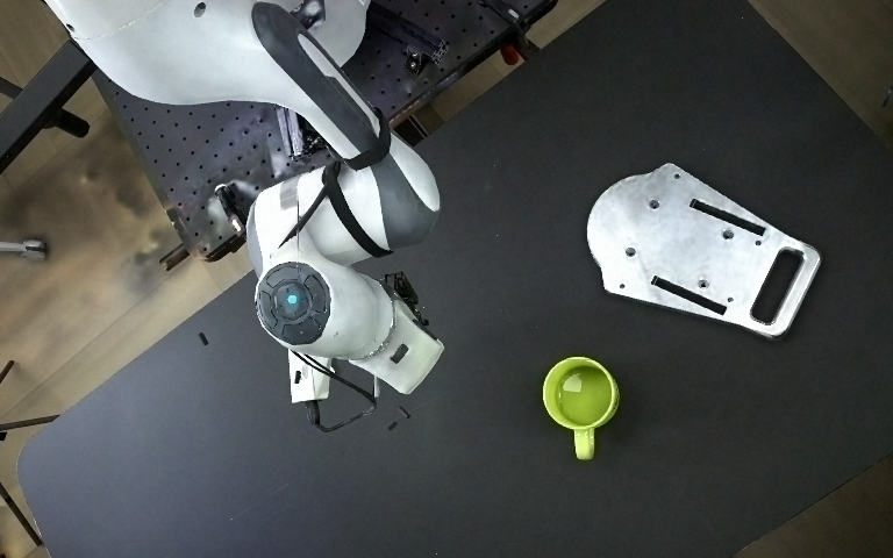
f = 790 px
[request] If you measured the silver metal plate at pixel (x=690, y=252) with a tape, what would you get along its longest side? Answer in a sentence.
[reply] The longest measurement of the silver metal plate at pixel (x=690, y=252) is around 0.28 meters.
[request] Edge to edge, how wide is the silver metal plate at pixel (x=690, y=252)? Answer in a sentence.
[reply] To fit around the silver metal plate at pixel (x=690, y=252), the fingers should spread 0.16 meters.
